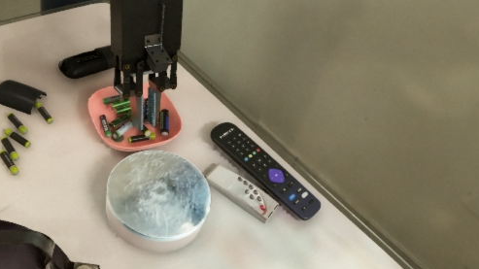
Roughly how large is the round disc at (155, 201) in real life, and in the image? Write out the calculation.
Actual size ~ 13.9 cm
Opposite edges: (105, 201), (210, 201)
Size in pixels = 210 - 105 = 105 px
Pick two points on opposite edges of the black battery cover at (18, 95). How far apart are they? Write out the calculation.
Actual size ~ 4.5 cm
Opposite edges: (14, 108), (23, 83)
Size in pixels = sqrt((23 - 14)**2 + (108 - 83)**2) = 27 px
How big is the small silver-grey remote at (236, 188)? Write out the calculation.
Actual size ~ 10.8 cm
Opposite edges: (210, 169), (271, 213)
Size in pixels = sqrt((271 - 210)**2 + (213 - 169)**2) = 75 px
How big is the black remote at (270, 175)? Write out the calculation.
Actual size ~ 19.9 cm
Opposite edges: (215, 126), (314, 214)
Size in pixels = sqrt((314 - 215)**2 + (214 - 126)**2) = 132 px
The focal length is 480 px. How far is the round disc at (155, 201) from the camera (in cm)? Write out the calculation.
Depth = focal length * actual size / size in pixels = 480 * 13.9 / 105 = 63.5 cm
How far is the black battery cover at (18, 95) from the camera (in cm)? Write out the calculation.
Depth = focal length * actual size / size in pixels = 480 * 4.5 / 27 = 80.0 cm
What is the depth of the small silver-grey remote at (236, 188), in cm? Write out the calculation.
Depth = focal length * actual size / size in pixels = 480 * 10.8 / 75 = 69.1 cm
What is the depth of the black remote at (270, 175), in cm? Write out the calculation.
Depth = focal length * actual size / size in pixels = 480 * 19.9 / 132 = 72.4 cm
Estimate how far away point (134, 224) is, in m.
0.589
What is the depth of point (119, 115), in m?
0.768
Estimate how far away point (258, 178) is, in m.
0.708
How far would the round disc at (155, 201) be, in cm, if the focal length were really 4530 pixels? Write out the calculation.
Depth = focal length * actual size / size in pixels = 4530 * 13.9 / 105 = 599.7 cm
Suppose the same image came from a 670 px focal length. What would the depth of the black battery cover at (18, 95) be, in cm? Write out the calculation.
Depth = focal length * actual size / size in pixels = 670 * 4.5 / 27 = 111.7 cm
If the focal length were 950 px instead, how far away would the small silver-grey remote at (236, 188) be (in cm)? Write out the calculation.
Depth = focal length * actual size / size in pixels = 950 * 10.8 / 75 = 136.8 cm
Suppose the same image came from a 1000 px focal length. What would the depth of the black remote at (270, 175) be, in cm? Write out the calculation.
Depth = focal length * actual size / size in pixels = 1000 * 19.9 / 132 = 150.8 cm
